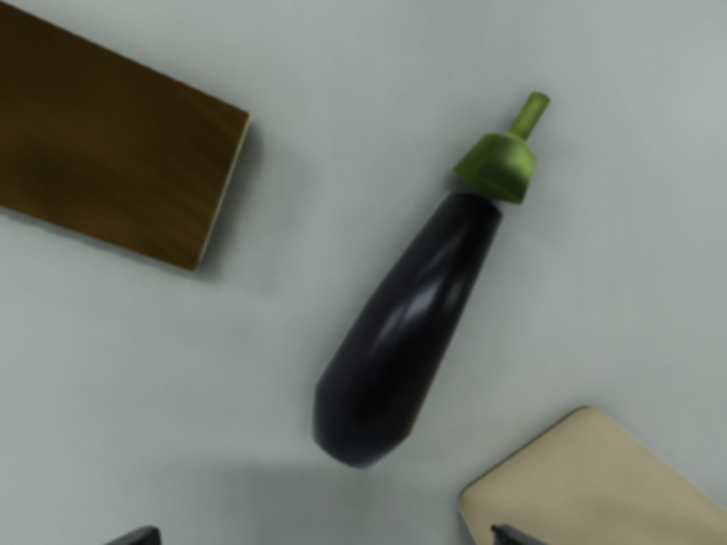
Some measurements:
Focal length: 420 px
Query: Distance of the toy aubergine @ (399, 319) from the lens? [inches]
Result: 6.5 inches
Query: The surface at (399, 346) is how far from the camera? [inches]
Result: 6.5 inches
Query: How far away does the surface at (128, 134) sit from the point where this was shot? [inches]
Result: 5.5 inches
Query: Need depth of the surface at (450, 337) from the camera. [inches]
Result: 6.9 inches
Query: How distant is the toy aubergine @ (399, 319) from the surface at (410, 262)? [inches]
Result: 1.0 inches
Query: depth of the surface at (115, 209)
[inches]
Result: 5.8 inches
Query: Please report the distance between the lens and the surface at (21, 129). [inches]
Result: 5.3 inches
